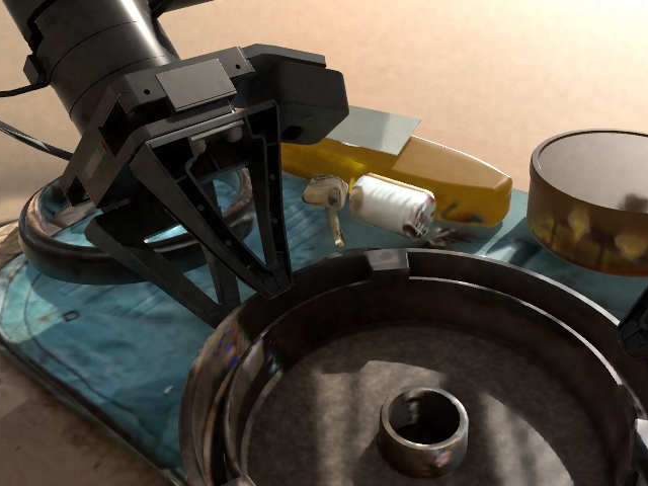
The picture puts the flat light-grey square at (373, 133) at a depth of 19.2 in.
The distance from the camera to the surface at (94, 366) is 14.1 in.
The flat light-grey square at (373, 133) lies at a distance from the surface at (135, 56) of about 8.7 in.
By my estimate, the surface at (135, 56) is 11.7 in from the camera.
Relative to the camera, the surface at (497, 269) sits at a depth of 13.0 in.
